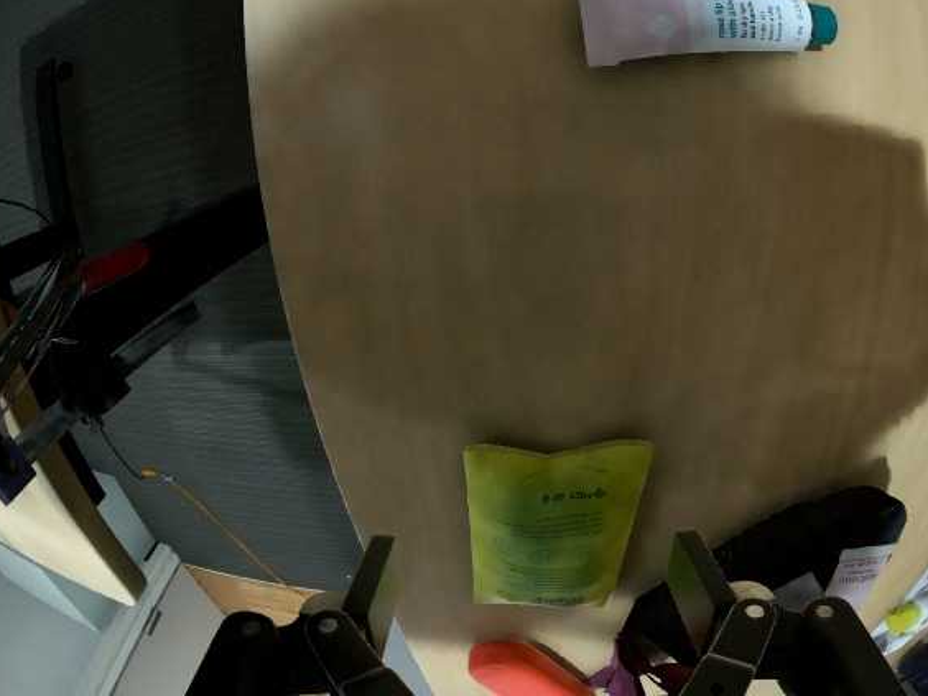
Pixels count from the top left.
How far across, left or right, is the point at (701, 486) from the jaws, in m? 0.066m right
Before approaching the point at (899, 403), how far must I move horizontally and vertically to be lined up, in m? 0.160m right, then 0.034m up
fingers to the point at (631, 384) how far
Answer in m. Roughly 0.061m
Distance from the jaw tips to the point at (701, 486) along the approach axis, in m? Roughly 0.020m
